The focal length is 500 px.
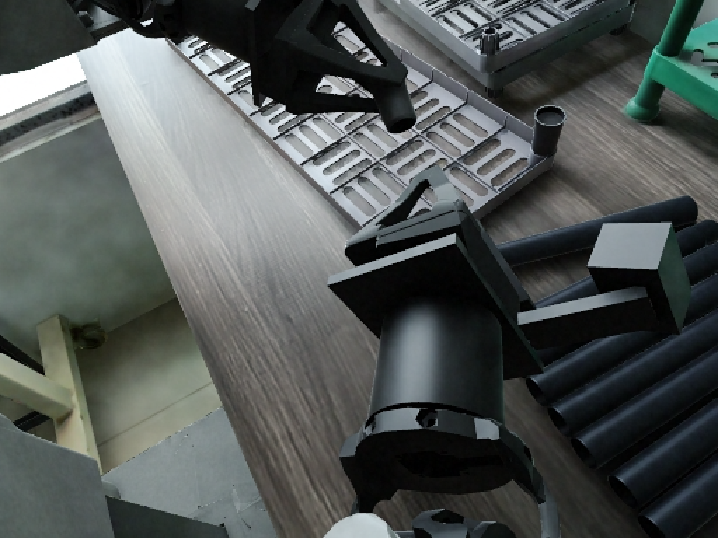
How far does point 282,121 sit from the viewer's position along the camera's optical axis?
587mm

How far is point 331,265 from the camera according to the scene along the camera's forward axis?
0.469 meters

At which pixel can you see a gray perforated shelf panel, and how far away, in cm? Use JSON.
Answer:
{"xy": [508, 128], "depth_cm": 52.4}

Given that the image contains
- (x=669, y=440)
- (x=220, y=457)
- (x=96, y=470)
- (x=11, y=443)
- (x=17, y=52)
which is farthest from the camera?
(x=220, y=457)

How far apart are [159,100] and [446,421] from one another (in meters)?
0.623

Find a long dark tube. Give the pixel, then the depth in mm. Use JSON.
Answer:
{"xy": [654, 474], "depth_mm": 316}

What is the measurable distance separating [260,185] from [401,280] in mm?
359

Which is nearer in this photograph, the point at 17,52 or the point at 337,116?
the point at 17,52

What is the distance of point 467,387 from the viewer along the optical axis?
19.1 cm

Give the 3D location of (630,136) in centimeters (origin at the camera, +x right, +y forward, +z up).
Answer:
(27.5, 50.1, 13.4)

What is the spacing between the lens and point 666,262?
17.9cm

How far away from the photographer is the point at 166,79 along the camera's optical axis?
67.5cm

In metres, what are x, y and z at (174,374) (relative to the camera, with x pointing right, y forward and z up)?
(-0.471, 1.266, -0.271)

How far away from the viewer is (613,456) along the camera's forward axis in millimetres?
332

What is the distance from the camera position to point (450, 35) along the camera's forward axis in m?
0.543

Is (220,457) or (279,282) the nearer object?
(279,282)

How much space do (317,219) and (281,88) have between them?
16.5 cm

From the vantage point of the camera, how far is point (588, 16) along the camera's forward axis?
0.533m

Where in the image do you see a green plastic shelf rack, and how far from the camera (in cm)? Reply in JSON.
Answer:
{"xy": [703, 94], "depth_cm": 43.8}

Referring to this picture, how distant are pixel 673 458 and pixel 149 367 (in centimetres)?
123.1
